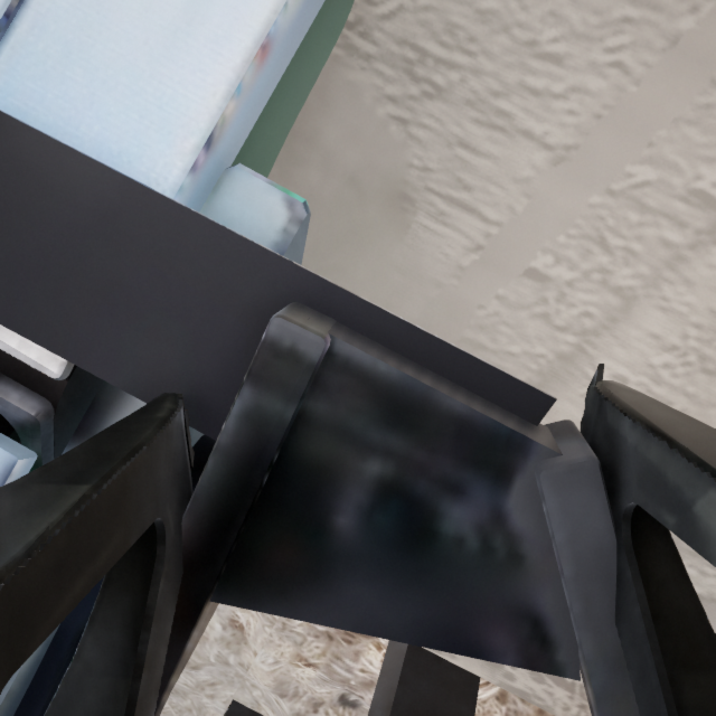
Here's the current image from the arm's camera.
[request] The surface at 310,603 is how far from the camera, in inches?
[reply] It's 4.0 inches away.
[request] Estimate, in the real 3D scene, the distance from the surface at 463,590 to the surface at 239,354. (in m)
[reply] Estimated: 0.045 metres.
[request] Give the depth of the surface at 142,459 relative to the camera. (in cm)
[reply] It's 8.0 centimetres away.
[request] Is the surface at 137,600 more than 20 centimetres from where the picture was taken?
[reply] No
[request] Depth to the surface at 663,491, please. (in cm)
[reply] 7.8 centimetres, roughly.
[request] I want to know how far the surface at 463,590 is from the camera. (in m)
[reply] 0.098 metres or so.
